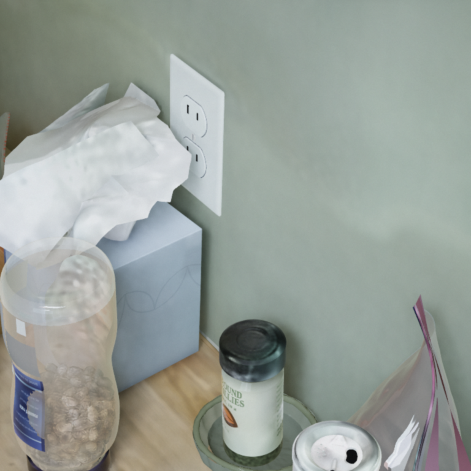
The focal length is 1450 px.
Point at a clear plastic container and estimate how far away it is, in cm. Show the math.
Position in the image: (64, 334)
Edge pixels: (9, 356), (112, 351)
Size in the image = √((112 - 9)² + (356 - 351)²) = 103 px
Real size ≈ 7.3 cm
Distance = focal length × real size / size in the image = 1450 × 7.3 / 103 = 102.8 cm
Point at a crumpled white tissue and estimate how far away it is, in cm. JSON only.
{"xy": [81, 197], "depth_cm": 108.1}
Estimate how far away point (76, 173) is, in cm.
107.8
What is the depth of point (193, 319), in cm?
119.9
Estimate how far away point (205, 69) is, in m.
1.088
